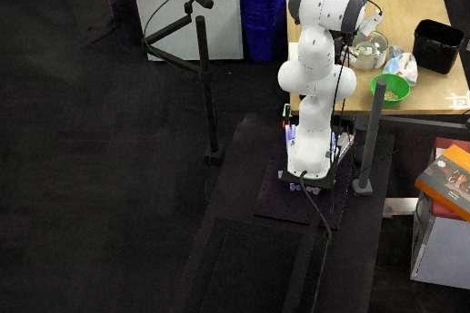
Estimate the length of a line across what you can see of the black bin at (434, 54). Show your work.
True size: about 19.2 cm
Opposite edges: (427, 69), (443, 23)
Size in the image = sqrt((443 - 427)^2 + (69 - 23)^2) = 49 px
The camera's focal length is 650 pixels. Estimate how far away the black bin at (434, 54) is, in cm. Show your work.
Depth = focal length * true size / size in the image = 650 * 19.2 / 49 = 254.7 cm
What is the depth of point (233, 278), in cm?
196.9
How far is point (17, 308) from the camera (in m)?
2.822
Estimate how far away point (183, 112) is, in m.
3.563
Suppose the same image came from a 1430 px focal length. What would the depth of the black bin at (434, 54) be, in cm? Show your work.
Depth = focal length * true size / size in the image = 1430 * 19.2 / 49 = 560.3 cm
